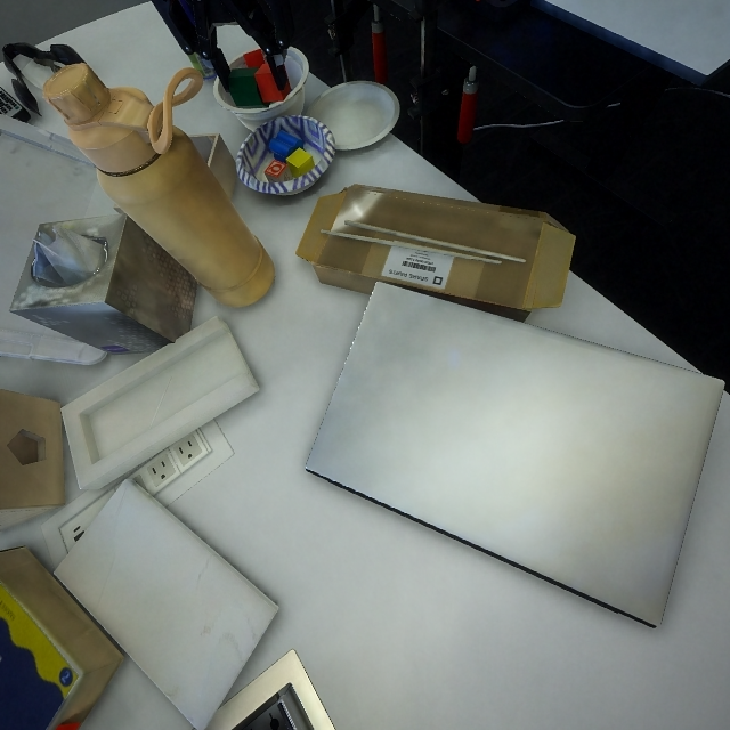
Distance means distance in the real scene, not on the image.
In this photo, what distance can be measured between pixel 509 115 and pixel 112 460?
188.5cm

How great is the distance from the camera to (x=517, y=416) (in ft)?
1.103

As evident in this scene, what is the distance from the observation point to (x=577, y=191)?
1336 millimetres

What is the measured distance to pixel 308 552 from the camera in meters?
0.360

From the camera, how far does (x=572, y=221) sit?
4.250ft

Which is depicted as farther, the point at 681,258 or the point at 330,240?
the point at 681,258

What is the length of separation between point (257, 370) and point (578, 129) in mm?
1745

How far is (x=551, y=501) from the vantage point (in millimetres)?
318

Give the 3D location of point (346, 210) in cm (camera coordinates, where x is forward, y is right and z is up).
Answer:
(44.0, -2.4, 19.9)

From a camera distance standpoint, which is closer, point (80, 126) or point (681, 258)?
point (80, 126)

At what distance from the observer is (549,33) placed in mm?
354

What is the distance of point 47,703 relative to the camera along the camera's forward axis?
0.302 m

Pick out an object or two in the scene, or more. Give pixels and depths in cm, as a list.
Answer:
- silver laptop (536,463): 32.6 cm
- tan water bottle (211,220): 34.0 cm
- white tray (134,432): 41.7 cm

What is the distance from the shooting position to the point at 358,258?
0.416 m

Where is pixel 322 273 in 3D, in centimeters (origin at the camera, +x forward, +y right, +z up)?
(43.7, -5.5, 11.7)

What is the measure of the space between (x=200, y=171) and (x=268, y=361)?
0.215 meters

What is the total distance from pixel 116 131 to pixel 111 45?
0.778m

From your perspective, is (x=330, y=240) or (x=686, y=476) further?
(x=330, y=240)
